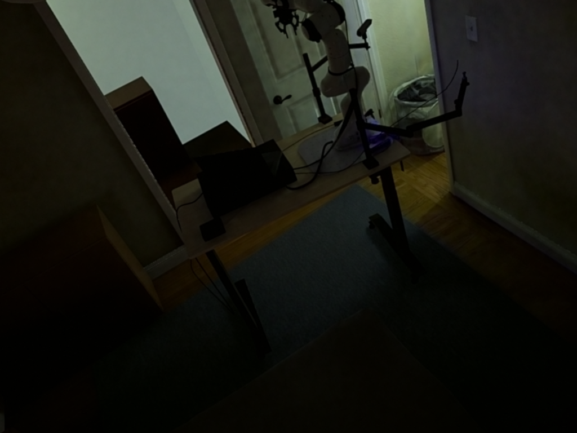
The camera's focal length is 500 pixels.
Input: What distance separates the laptop at column 257, row 163 from the camera? Answer in a sentence.
Output: The camera is 8.1 feet from the laptop at column 257, row 163.
Input: In this picture, how far from the camera is the light switch at column 474, row 33? Tell me briefly.
Output: Approximately 8.4 feet.
Input: Please compute the straight-line distance between the light switch at column 474, row 33 and the laptop at column 257, row 163. Tell me briefly.
Output: 4.2 feet
Input: Can you tell if the surface at column 46, row 213 is more than 5 feet away from the camera? Answer yes or no.
Output: yes
Input: How far is the surface at column 50, row 272 away from the surface at column 88, row 116? Tell me briefly.
Output: 3.2 feet or so.
Input: Who is nearer to the camera, the surface at column 110, row 137 or the surface at column 395, row 197? Tell me briefly.
Output: the surface at column 395, row 197
Input: closer one? the surface at column 80, row 157 / the surface at column 22, row 10
Answer in a sentence.
Output: The surface at column 22, row 10 is nearer the lens.
Input: If you stretched a string from the surface at column 395, row 197 straight to the surface at column 22, row 10, how long would it be? Answer in a sentence.
Output: That's roughly 7.5 feet.
